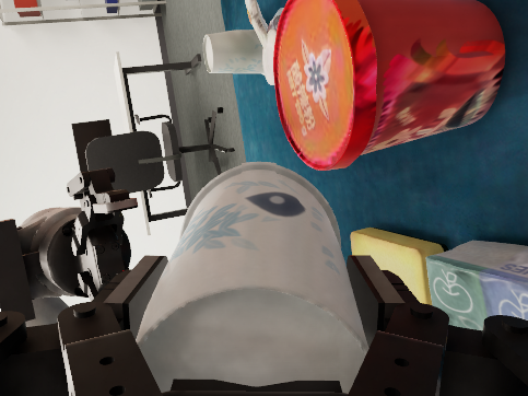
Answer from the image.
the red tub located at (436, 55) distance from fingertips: 7.6 inches
